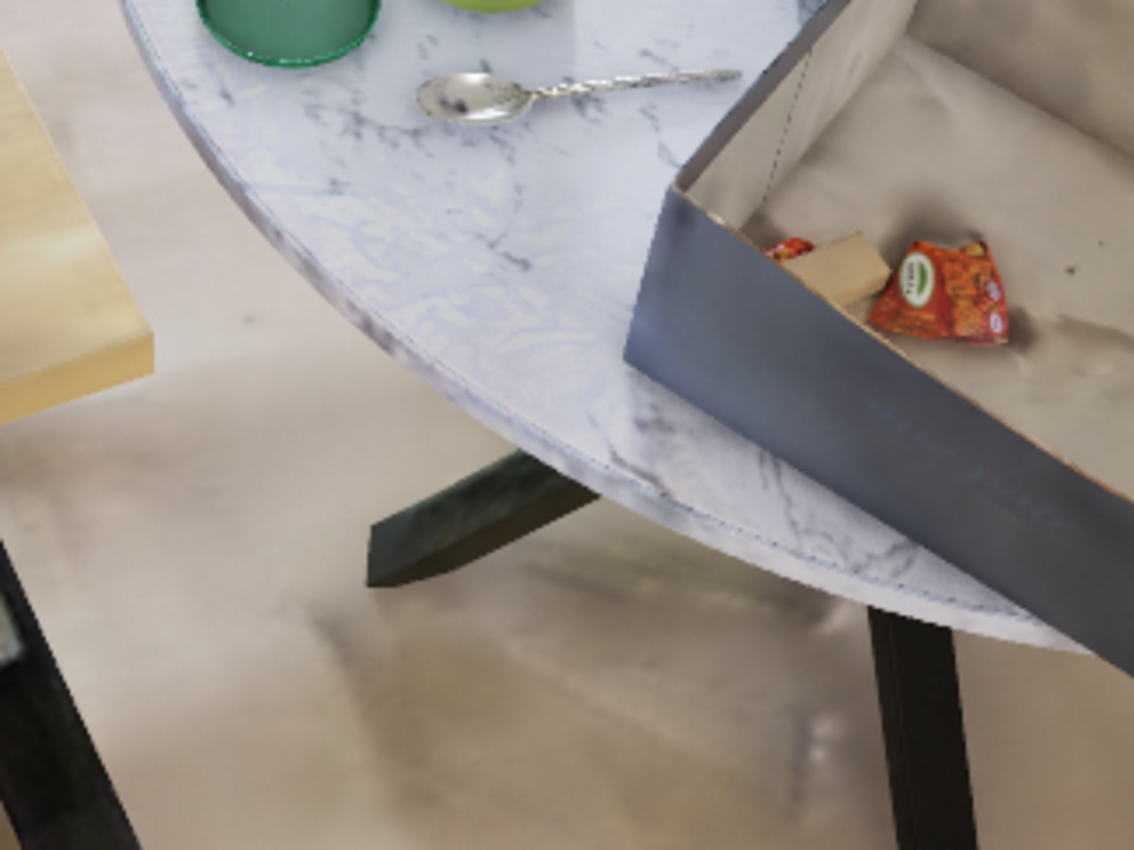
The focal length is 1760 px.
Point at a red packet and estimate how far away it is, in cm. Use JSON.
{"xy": [974, 264], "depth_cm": 80.8}
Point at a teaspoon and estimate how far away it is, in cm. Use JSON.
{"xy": [449, 99], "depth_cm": 82.4}
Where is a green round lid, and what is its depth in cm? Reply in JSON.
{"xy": [285, 8], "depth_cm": 84.5}
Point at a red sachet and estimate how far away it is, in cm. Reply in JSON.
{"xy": [918, 316], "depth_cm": 78.4}
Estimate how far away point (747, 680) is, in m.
1.483
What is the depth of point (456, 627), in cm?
146.7
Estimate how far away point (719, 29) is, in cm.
88.7
